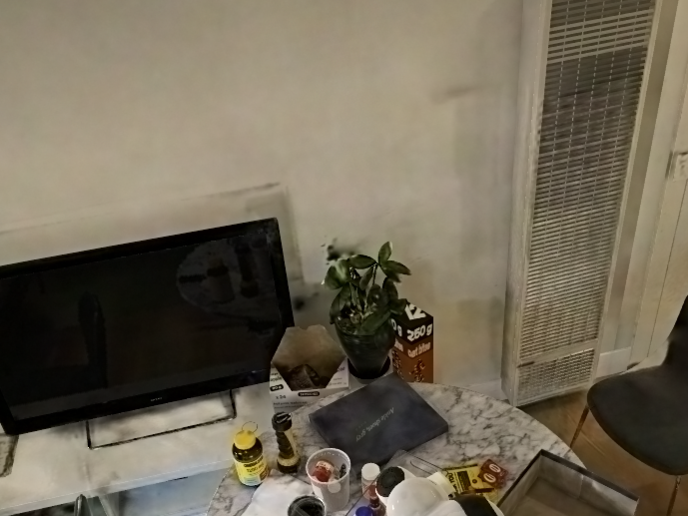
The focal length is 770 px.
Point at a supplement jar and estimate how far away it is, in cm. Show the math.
Position in the image: (251, 468)
Edges: (235, 466), (265, 459)
Span in pixels = √((265 − 235)² + (466 − 459)²) = 31 px
Physical span ≈ 8.1 cm
Distance from the camera = focal length × physical span ÷ span in pixels = 770 × 8.1 ÷ 31 = 201.2 cm
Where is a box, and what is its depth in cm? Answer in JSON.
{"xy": [556, 509], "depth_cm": 198.2}
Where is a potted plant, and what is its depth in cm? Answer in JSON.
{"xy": [369, 322], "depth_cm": 233.2}
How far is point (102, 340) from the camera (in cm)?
232.6
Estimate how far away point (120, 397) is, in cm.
245.4
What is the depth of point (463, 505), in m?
1.15
